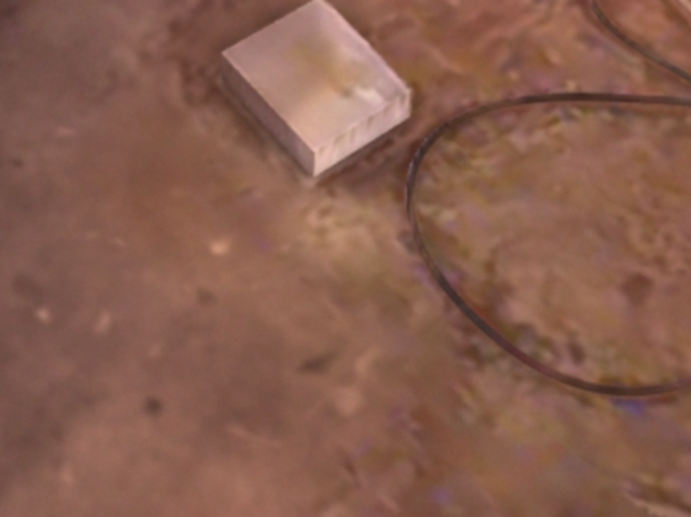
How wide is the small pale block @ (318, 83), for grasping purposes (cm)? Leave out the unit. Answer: 9
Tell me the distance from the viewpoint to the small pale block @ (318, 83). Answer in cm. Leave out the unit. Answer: 152
